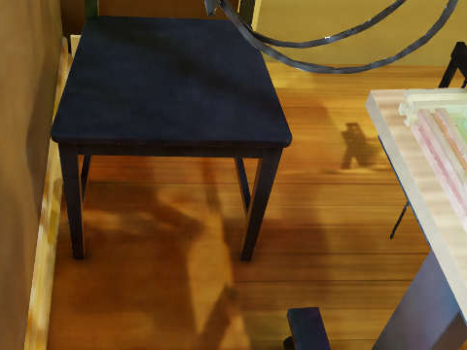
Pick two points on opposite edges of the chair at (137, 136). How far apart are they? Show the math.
Real size ≈ 48.2 cm
Opposite edges: (52, 124), (280, 158)
Size in pixels = √((280 − 52)² + (158 − 124)²) = 231 px
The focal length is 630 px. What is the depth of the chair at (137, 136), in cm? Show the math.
Distance = focal length × real size / size in pixels = 630 × 48.2 / 231 = 131.5 cm
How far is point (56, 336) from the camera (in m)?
1.469
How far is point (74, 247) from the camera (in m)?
1.576
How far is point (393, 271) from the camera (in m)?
1.650
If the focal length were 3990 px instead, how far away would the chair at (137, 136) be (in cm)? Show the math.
Distance = focal length × real size / size in pixels = 3990 × 48.2 / 231 = 832.5 cm
